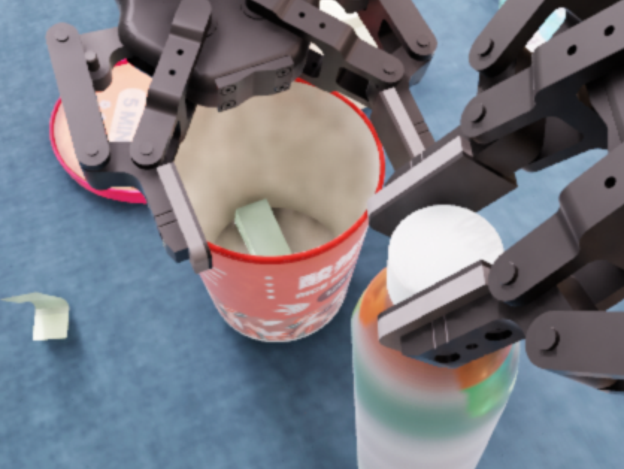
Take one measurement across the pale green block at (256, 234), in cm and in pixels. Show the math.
Actual size ~ 2.1 cm
Edge pixels: (244, 240), (277, 225)
Size in the image = sqrt((277 - 244)**2 + (240 - 225)**2) = 36 px
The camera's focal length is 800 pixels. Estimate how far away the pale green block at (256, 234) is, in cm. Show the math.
Depth = focal length * actual size / size in the image = 800 * 2.1 / 36 = 46.7 cm
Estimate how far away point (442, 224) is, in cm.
21.1
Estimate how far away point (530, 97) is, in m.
0.185
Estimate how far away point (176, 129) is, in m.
0.307
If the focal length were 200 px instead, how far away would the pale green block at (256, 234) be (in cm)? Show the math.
Depth = focal length * actual size / size in the image = 200 * 2.1 / 36 = 11.7 cm
